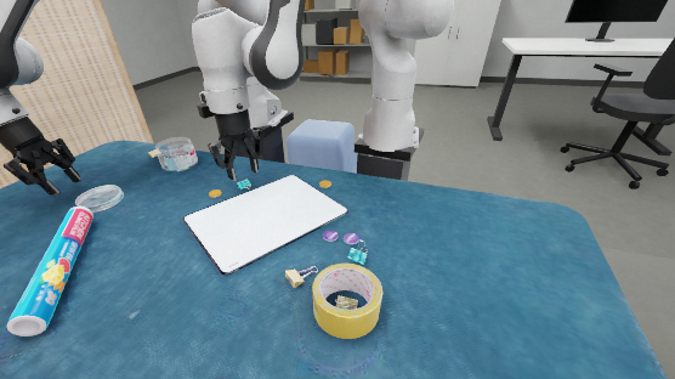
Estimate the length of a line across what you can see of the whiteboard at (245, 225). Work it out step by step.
Physical span ≈ 30.4 cm
Edges: (202, 247), (319, 189)
Apparent span = √((319 - 202)² + (247 - 189)²) = 131 px
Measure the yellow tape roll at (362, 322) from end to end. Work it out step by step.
Physical span ≈ 10.9 cm
Edges: (347, 263), (347, 338)
Apparent span = 338 - 263 = 75 px
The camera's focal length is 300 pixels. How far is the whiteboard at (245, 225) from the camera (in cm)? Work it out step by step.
Depth = focal length · physical span / apparent span = 300 · 30.4 / 131 = 69.6 cm
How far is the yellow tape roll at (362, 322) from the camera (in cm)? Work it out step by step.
Depth = focal length · physical span / apparent span = 300 · 10.9 / 75 = 43.6 cm
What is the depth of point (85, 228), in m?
0.625
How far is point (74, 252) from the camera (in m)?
0.564
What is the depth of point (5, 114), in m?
0.625
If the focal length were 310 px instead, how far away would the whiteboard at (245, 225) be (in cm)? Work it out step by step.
Depth = focal length · physical span / apparent span = 310 · 30.4 / 131 = 71.9 cm
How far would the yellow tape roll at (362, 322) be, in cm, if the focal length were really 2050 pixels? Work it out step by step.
Depth = focal length · physical span / apparent span = 2050 · 10.9 / 75 = 297.9 cm
